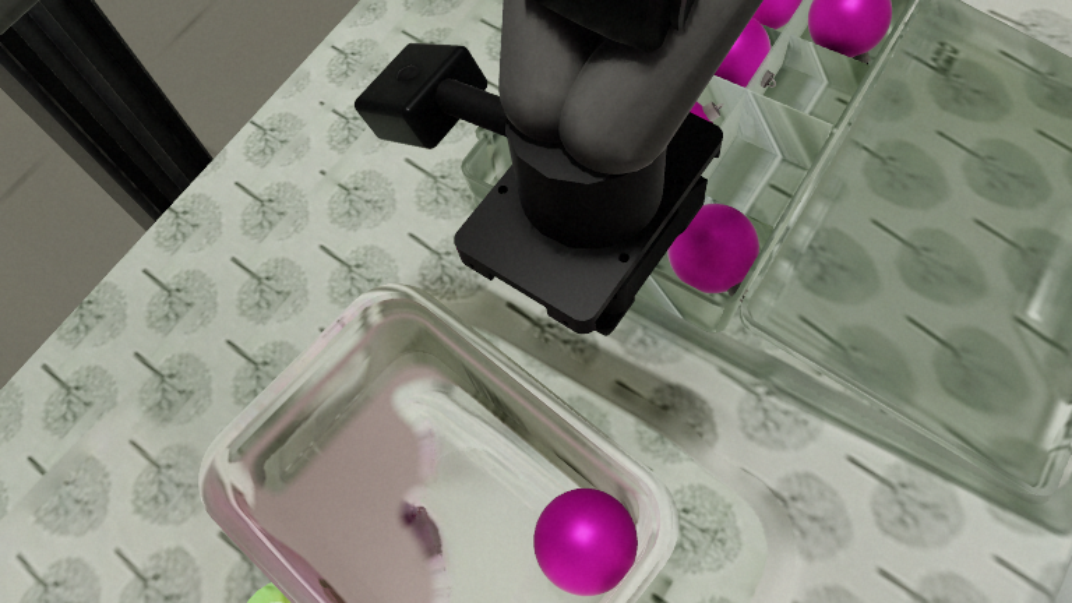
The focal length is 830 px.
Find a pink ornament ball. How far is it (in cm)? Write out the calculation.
Location: (582, 552)
Edge pixels: (585, 488), (585, 596)
Apparent size = 596 − 488 = 108 px
True size ≈ 5.4 cm
Distance = focal length × true size ÷ apparent size = 830 × 5.4 ÷ 108 = 41.5 cm
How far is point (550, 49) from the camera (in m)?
0.26
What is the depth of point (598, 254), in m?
0.31
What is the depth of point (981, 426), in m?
0.48
